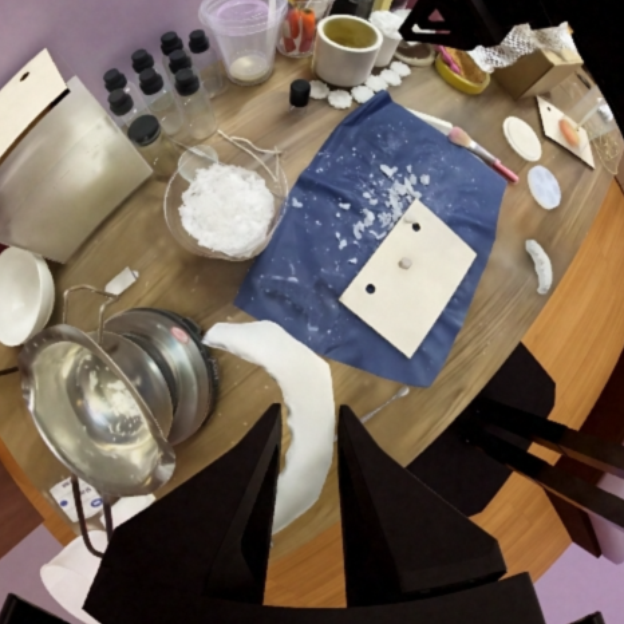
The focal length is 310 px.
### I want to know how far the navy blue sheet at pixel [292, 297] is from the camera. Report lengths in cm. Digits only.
31.5

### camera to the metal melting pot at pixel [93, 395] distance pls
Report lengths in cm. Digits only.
21.4

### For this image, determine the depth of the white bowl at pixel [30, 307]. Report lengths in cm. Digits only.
27.5

